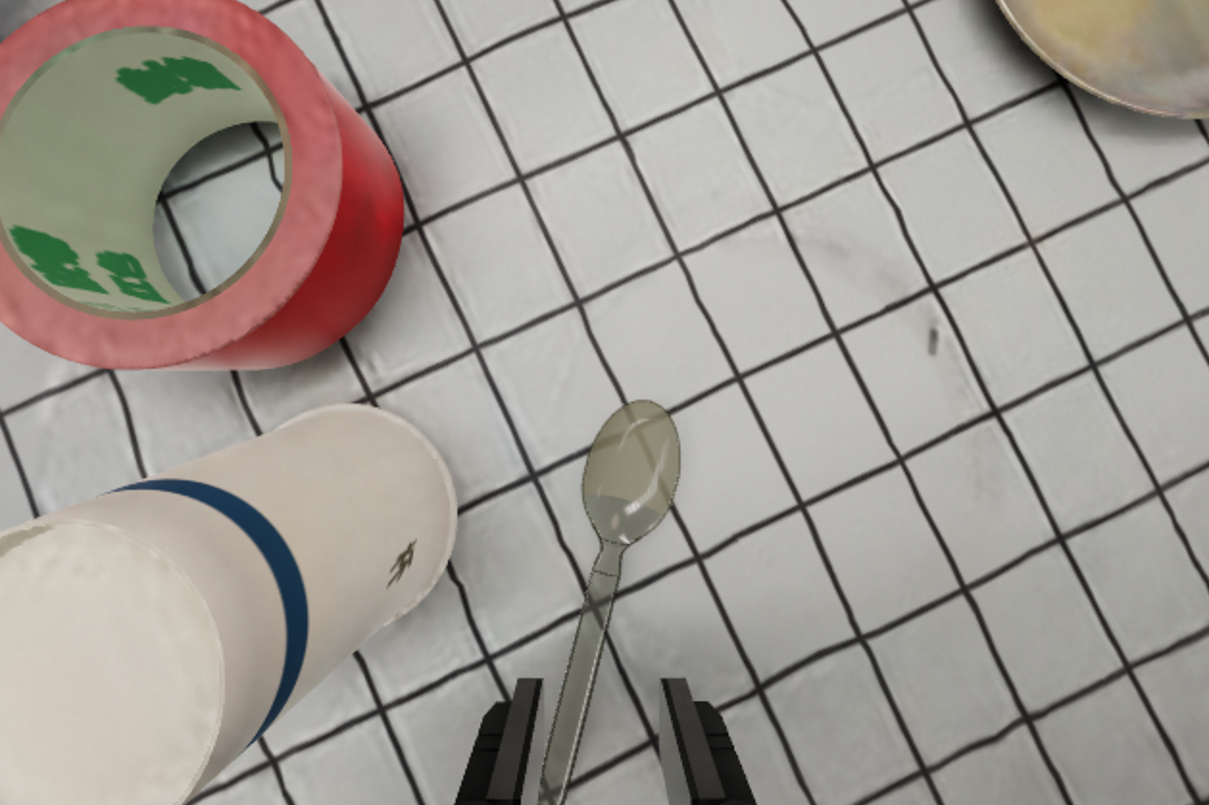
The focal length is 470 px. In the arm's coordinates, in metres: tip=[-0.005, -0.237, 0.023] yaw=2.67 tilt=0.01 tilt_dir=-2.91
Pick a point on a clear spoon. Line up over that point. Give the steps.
Clear spoon: pixel (627, 512)
Spot straight below the gripper: (599, 663)
Error right in the picture ≈ 0.009 m
Error up in the picture ≈ 0.045 m
Picture right, in the arm's axes = (cos(yaw), sin(yaw)) = (cos(2.67), sin(2.67)) = (-0.891, 0.454)
Picture up, in the arm's axes = (-sin(yaw), cos(yaw)) = (-0.454, -0.891)
Move = error right × picture right + error up × picture up = 0.009 × (-0.891, 0.454) + 0.045 × (-0.454, -0.891) = (-0.028, -0.036) m
Goal = tip + move = (-0.005, -0.237) + (-0.028, -0.036) = (-0.033, -0.273) m
Length of the move = √((-0.028)² + (-0.036)²) = 0.046 m
Lined up before the move (within 0.02 m)? 0.046 ≥ 0.02, so no
